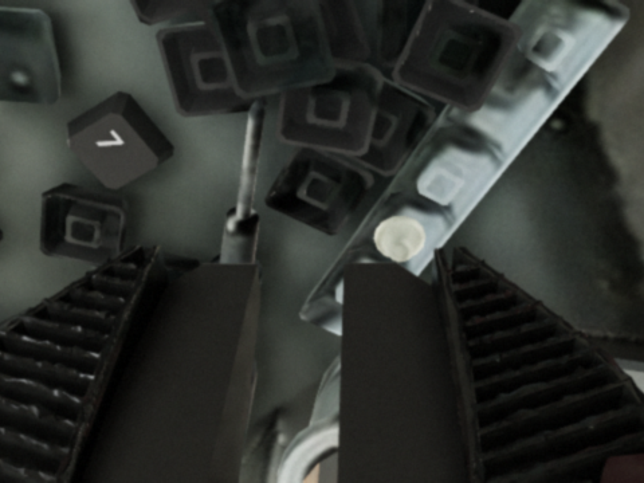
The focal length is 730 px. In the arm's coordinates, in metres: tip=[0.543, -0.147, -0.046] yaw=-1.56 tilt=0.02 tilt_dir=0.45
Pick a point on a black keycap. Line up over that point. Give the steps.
Black keycap: at (95, 137)
Going straight down, the gripper lands at: (313, 177)
Gap right in the image ≈ -0.042 m
Gap up in the image ≈ 0.010 m
Image right, in the arm's axes = (cos(yaw), sin(yaw)) = (cos(-1.56), sin(-1.56)) = (0.011, -1.000)
Image up, in the arm's axes = (-sin(yaw), cos(yaw)) = (1.000, 0.011)
Move = gap right × image right + gap up × image up = -0.042 × (0.011, -1.000) + 0.010 × (1.000, 0.011) = (0.010, 0.042) m
Target = tip + move = (0.543, -0.147) + (0.010, 0.042) = (0.553, -0.105) m
Distance to move = √(0.010² + 0.042²) = 0.043 m
Already lined up (within 0.02 m)? 0.043 ≥ 0.02, so no
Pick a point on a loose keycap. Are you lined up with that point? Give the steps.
Loose keycap: at (3, 71)
Going straight down, the gripper lands at: (313, 177)
Gap right in the image ≈ -0.056 m
Gap up in the image ≈ 0.024 m
Image right, in the arm's axes = (cos(yaw), sin(yaw)) = (cos(-1.56), sin(-1.56)) = (0.011, -1.000)
Image up, in the arm's axes = (-sin(yaw), cos(yaw)) = (1.000, 0.011)
Move = gap right × image right + gap up × image up = -0.056 × (0.011, -1.000) + 0.024 × (1.000, 0.011) = (0.023, 0.056) m
Target = tip + move = (0.543, -0.147) + (0.023, 0.056) = (0.566, -0.091) m
Distance to move = √(0.023² + 0.056²) = 0.061 m
Lined up (within 0.02 m)? 0.061 ≥ 0.02, so no
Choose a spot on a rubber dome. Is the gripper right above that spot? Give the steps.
Rubber dome: at (399, 242)
Going straight down, the gripper lands at: (313, 177)
Gap right in the image ≈ 0.018 m
Gap up in the image ≈ -0.010 m
Image right, in the arm's axes = (cos(yaw), sin(yaw)) = (cos(-1.56), sin(-1.56)) = (0.011, -1.000)
Image up, in the arm's axes = (-sin(yaw), cos(yaw)) = (1.000, 0.011)
Move = gap right × image right + gap up × image up = 0.018 × (0.011, -1.000) + (-0.010) × (1.000, 0.011) = (-0.010, -0.018) m
Target = tip + move = (0.543, -0.147) + (-0.010, -0.018) = (0.533, -0.165) m
Distance to move = √((-0.010)² + (-0.018)²) = 0.021 m
Lined up (within 0.02 m)? 0.021 ≥ 0.02, so no
